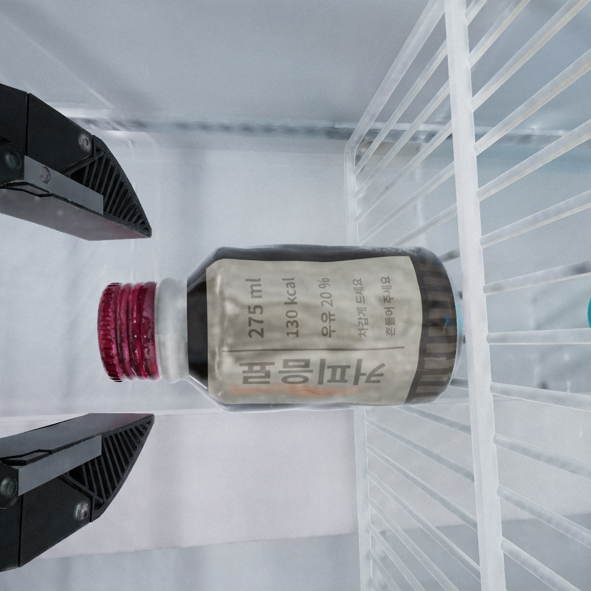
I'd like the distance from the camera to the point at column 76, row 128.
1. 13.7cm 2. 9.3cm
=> 1.
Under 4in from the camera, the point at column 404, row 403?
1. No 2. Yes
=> 1.
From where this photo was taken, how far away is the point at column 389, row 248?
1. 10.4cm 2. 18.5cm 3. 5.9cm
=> 2.
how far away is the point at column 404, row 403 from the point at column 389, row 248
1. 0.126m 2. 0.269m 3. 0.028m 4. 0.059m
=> 4.
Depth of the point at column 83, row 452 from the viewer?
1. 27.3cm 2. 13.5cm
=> 2.
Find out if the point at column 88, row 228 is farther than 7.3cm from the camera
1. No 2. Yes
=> 2.
